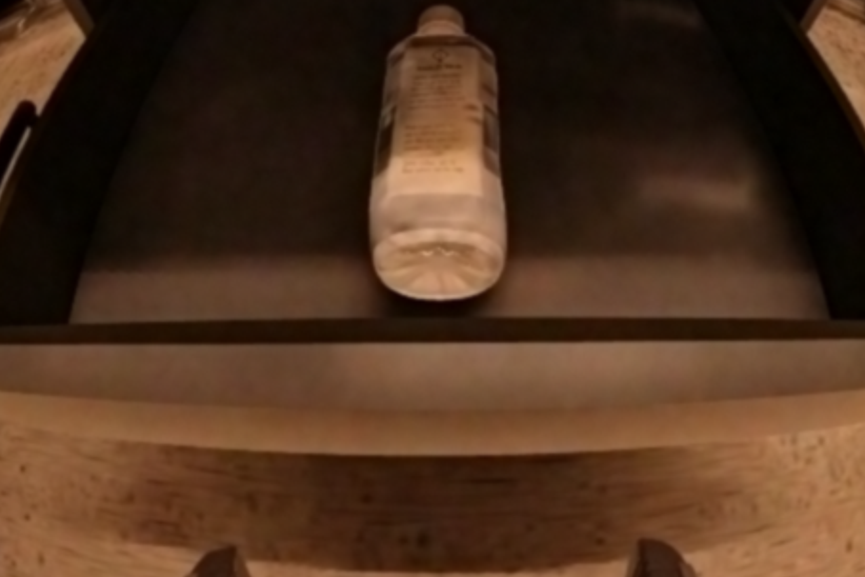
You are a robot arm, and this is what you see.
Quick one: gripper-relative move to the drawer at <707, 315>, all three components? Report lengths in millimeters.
149 millimeters to the right, 44 millimeters up and 123 millimeters forward.
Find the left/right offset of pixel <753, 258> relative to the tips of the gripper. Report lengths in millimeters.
193 millimeters to the right.
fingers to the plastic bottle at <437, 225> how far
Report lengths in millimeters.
Approx. 122 millimeters.
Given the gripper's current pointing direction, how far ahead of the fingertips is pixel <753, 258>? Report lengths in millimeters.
Approx. 147 millimeters.
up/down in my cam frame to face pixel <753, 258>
Up.
